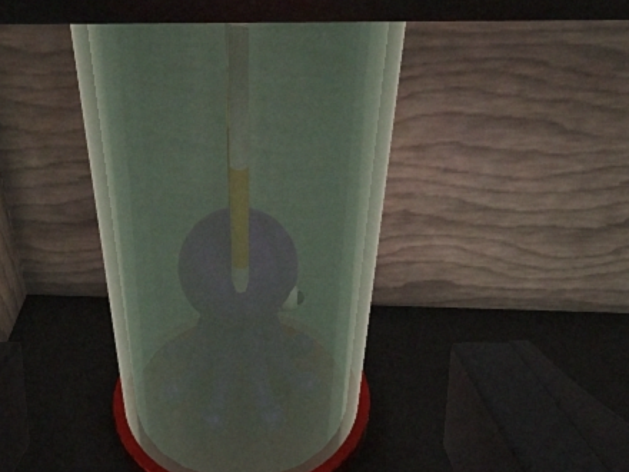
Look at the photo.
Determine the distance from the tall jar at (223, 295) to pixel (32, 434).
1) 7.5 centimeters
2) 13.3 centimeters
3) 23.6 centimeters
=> 1) 7.5 centimeters
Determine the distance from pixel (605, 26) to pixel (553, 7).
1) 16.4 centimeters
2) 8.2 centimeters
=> 1) 16.4 centimeters
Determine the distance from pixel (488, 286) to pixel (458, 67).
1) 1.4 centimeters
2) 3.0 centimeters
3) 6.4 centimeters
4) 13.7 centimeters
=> 3) 6.4 centimeters
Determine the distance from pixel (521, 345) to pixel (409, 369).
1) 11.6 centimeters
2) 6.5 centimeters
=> 2) 6.5 centimeters
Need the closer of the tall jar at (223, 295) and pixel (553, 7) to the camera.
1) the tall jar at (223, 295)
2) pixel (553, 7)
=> 2) pixel (553, 7)
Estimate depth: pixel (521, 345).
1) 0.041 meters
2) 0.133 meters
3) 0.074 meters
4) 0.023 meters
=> 2) 0.133 meters
